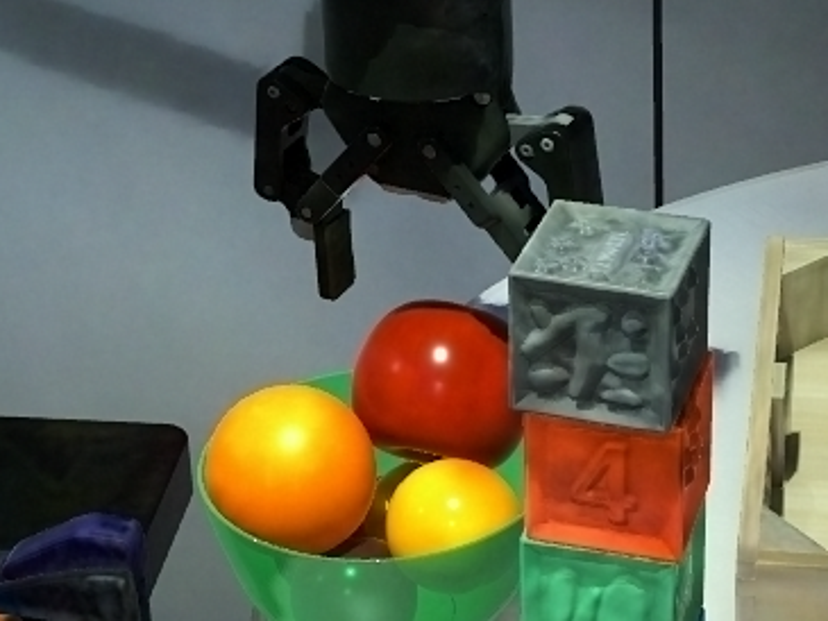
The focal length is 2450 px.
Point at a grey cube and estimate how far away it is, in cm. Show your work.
Pixel: (611, 266)
Edges: (593, 423), (621, 208)
Size in pixels = sqrt((621 - 593)**2 + (423 - 208)**2) = 217 px
Physical size ~ 7.4 cm
Distance = focal length * physical size / size in pixels = 2450 * 7.4 / 217 = 83.5 cm
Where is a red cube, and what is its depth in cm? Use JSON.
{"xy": [600, 479], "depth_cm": 81.7}
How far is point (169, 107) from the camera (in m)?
1.868
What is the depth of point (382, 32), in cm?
93.8
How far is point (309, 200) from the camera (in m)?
1.023
